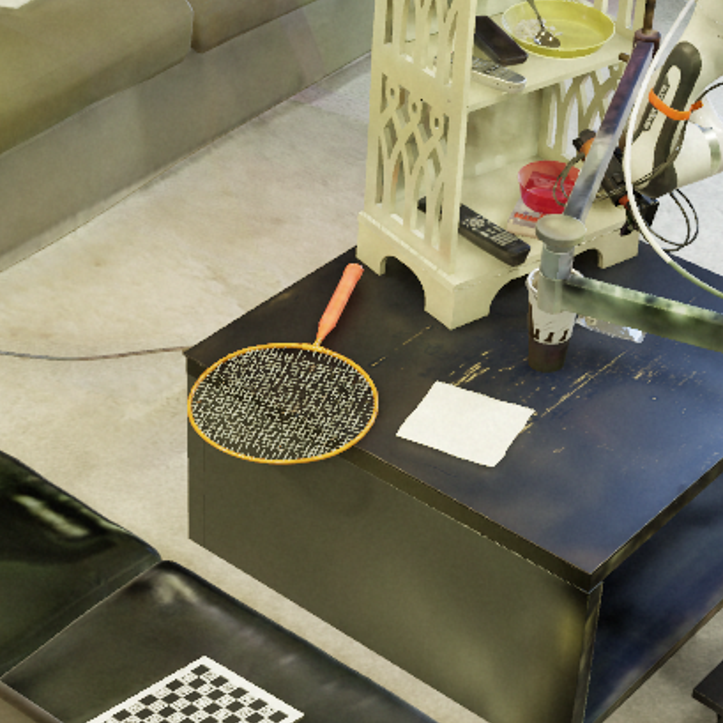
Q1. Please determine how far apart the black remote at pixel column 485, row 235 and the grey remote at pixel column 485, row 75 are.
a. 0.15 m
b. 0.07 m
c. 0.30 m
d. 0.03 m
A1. c

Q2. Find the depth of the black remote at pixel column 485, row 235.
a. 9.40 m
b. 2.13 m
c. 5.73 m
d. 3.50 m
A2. d

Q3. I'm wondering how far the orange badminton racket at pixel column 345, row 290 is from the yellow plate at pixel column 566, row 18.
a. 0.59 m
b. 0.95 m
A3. a

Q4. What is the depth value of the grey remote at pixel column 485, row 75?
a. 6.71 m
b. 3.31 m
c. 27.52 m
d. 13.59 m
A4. b

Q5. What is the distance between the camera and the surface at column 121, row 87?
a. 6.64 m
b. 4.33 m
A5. b

